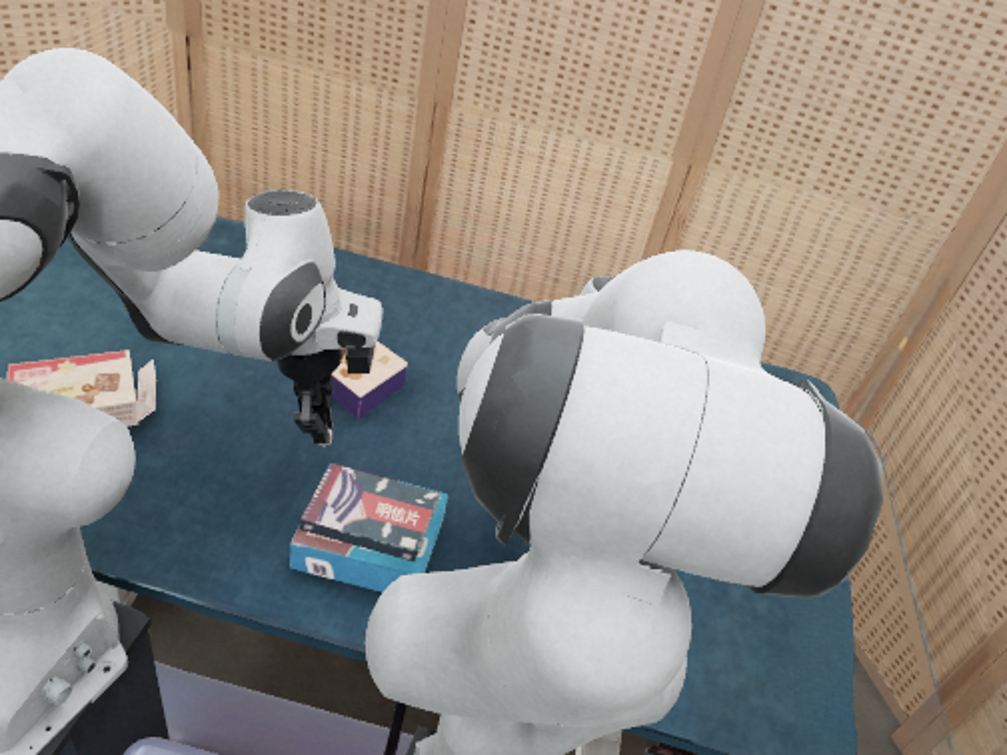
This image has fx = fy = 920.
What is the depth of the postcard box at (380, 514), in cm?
113.1
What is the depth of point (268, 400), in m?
1.34
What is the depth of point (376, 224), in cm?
199.9
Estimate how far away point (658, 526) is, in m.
0.44
